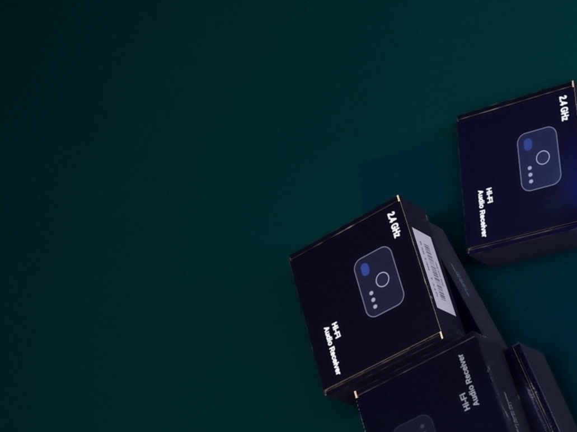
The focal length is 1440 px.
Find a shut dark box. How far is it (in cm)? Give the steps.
Position in the image: (511, 161)
Edges: (520, 96), (540, 256)
Span in pixels = √((540 - 520)² + (256 - 96)²) = 161 px
Actual span ≈ 11.3 cm
Distance from the camera = focal length × actual span / span in pixels = 1440 × 11.3 / 161 = 101.1 cm
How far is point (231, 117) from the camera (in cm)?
119.5
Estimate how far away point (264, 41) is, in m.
1.202
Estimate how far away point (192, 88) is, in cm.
123.0
